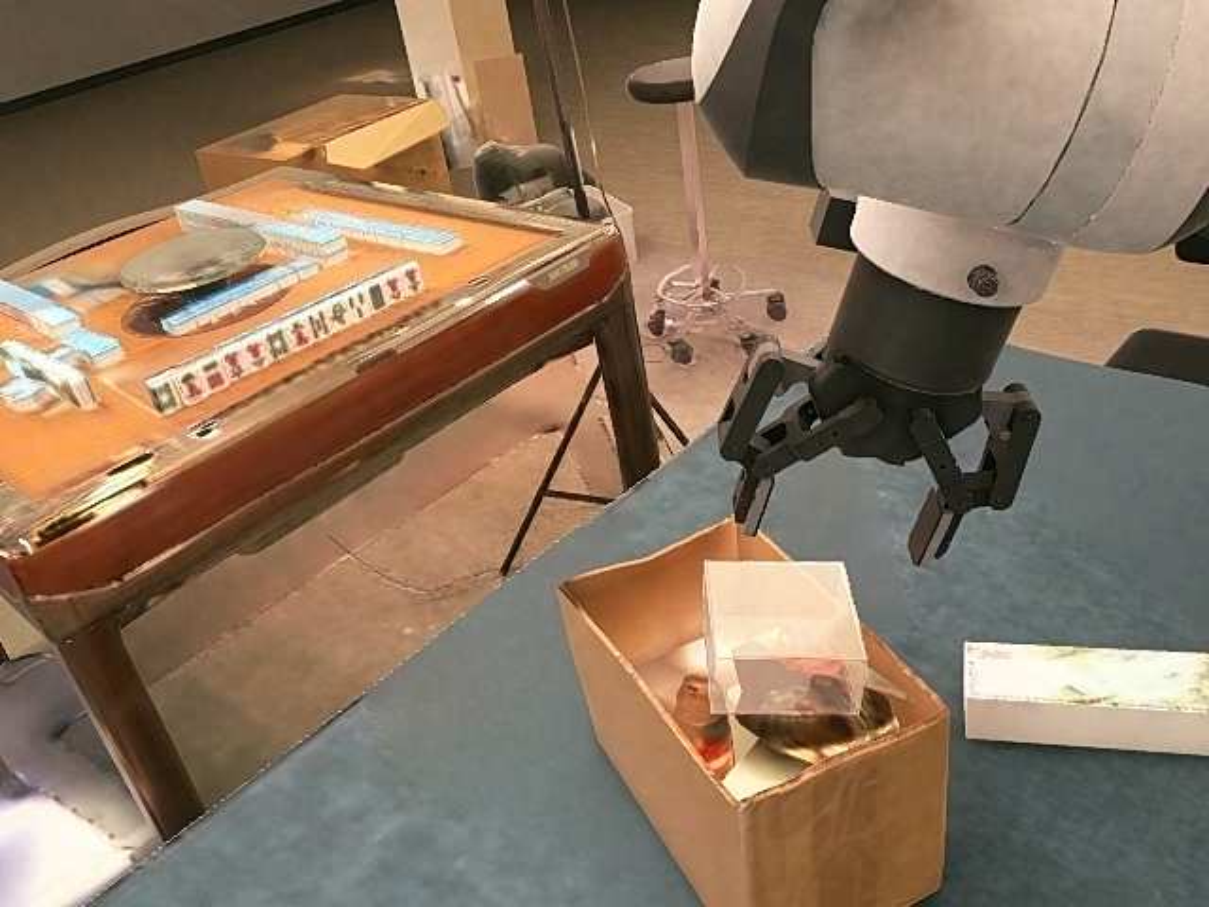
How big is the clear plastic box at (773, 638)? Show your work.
Actual size ≈ 8.7 cm
Edges: (705, 638), (863, 638)
Size in pixels = 863 - 705 = 158 px
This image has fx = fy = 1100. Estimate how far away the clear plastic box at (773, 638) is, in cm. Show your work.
Depth = focal length × actual size / size in pixels = 1100 × 8.7 / 158 = 60.6 cm
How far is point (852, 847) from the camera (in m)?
0.61
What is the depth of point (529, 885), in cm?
71.7
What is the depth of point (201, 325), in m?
1.64
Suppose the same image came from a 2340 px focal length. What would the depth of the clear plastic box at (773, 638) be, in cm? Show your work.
Depth = focal length × actual size / size in pixels = 2340 × 8.7 / 158 = 128.8 cm
